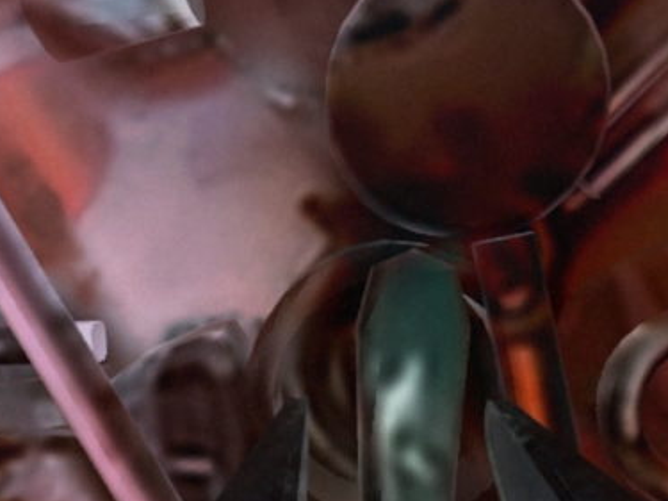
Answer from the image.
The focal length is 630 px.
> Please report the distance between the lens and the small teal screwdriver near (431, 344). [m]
Approx. 0.078 metres
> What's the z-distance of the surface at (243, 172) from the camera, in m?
Approx. 0.118 metres
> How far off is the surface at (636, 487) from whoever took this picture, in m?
Approx. 0.106 metres
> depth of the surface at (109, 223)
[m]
Approx. 0.118 metres
